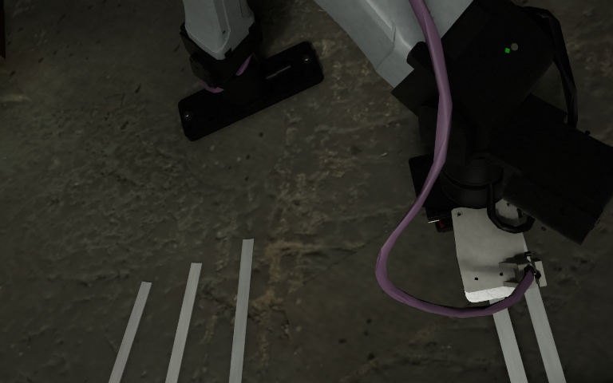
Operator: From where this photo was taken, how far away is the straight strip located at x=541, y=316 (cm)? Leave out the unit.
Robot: 52.6
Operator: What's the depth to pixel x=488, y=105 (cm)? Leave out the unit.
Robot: 31.4
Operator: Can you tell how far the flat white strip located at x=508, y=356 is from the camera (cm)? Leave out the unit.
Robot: 50.7
